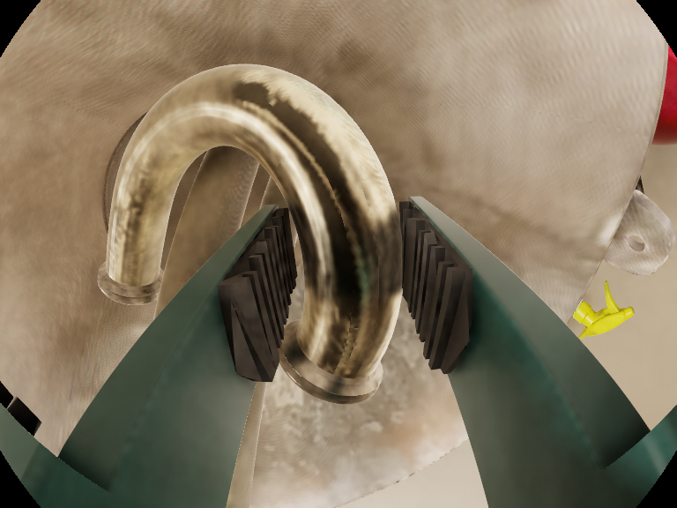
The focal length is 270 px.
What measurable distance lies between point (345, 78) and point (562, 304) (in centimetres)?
11.3

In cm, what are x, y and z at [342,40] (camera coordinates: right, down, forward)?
(0.1, -6.0, 5.9)

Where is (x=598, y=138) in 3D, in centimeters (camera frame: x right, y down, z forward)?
(5.2, -2.3, 3.2)

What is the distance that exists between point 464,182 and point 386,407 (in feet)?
0.416

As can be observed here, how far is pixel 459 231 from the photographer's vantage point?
0.165 ft

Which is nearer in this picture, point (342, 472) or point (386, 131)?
point (386, 131)

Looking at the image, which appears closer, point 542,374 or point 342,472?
point 542,374

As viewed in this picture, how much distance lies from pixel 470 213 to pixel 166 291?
0.115 metres

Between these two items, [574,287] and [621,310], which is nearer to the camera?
[574,287]

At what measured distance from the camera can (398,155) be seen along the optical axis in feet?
0.339

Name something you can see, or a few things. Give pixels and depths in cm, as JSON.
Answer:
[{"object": "bent metal pipe", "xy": [346, 269], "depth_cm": 6.4}]

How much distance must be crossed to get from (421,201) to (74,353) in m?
0.168

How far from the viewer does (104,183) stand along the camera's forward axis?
0.370 feet

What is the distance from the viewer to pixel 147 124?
7.1 centimetres

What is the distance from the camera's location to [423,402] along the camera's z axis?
0.127 meters

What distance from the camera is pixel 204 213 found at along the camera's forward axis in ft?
0.291

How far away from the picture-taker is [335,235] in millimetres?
63

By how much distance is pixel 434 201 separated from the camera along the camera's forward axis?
0.354ft
